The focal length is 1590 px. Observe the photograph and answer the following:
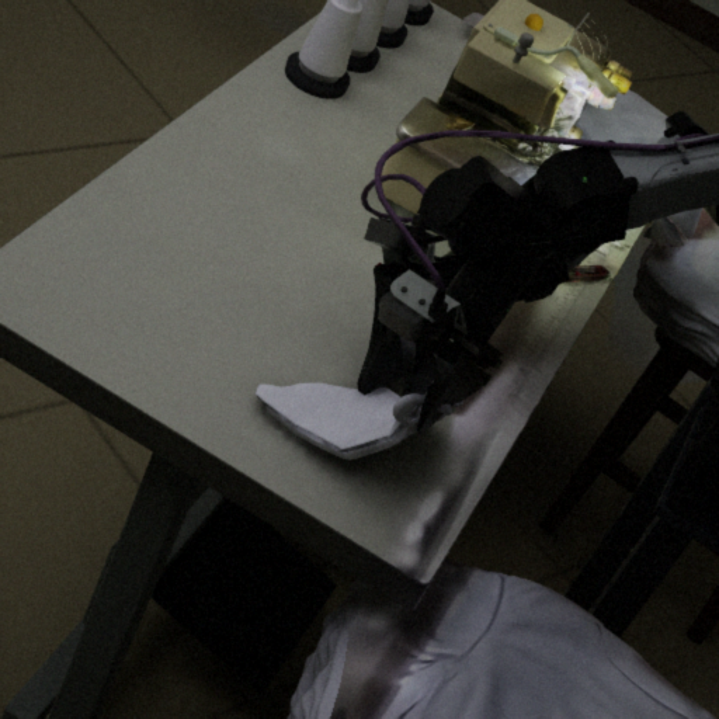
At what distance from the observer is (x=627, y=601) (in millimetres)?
1835

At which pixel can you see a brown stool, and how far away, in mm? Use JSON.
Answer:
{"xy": [645, 402], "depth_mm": 2510}

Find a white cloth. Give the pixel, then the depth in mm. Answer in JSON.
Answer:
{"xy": [367, 433], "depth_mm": 1504}

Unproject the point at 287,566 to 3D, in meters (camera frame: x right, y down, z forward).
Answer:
(-0.106, 0.304, 2.332)

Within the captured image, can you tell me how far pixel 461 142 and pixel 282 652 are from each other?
796 mm

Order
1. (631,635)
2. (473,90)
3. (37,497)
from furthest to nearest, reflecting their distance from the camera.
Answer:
1. (631,635)
2. (37,497)
3. (473,90)

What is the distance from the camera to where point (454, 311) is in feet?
4.391

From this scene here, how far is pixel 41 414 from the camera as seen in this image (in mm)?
2487

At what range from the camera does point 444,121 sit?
188.2 cm

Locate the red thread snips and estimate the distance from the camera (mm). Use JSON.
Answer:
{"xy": [601, 268], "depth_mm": 1943}

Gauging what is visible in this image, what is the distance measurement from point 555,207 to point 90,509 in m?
1.218

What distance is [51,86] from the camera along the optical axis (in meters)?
3.164

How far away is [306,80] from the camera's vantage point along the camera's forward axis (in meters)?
2.009

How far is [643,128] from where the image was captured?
2170mm

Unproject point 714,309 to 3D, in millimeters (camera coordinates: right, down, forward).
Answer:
(517, -73, 2318)

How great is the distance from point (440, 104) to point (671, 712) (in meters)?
0.771

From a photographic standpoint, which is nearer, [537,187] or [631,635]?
[537,187]

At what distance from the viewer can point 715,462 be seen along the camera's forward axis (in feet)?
5.530

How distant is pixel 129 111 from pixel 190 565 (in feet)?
4.159

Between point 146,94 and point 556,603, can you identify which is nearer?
point 556,603
